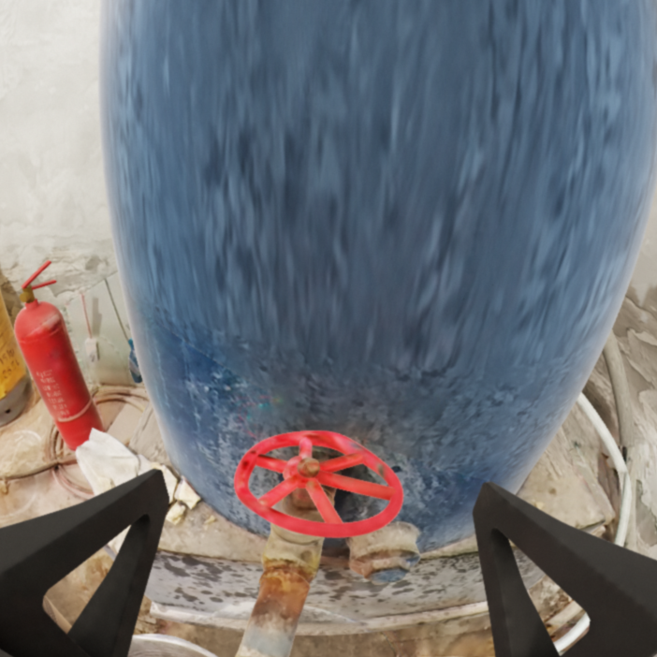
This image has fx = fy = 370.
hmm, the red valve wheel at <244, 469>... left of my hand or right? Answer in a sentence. Pretty sure it's left.
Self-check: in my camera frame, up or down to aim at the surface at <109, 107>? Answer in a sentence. Shift up, then it points at the surface at <109, 107>.
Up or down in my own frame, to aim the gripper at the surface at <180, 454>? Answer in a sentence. To aim directly at the surface at <180, 454>, the end effector must shift, in its own frame, down.
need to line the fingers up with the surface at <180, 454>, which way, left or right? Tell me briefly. Easy: left.
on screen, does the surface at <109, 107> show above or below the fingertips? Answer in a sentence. The surface at <109, 107> appears above the fingertips in the image.
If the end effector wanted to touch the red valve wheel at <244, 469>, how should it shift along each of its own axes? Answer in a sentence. The hand-frame displacement from the fingertips to the red valve wheel at <244, 469> is 3.6 cm left, 3.3 cm down and 4.9 cm forward.
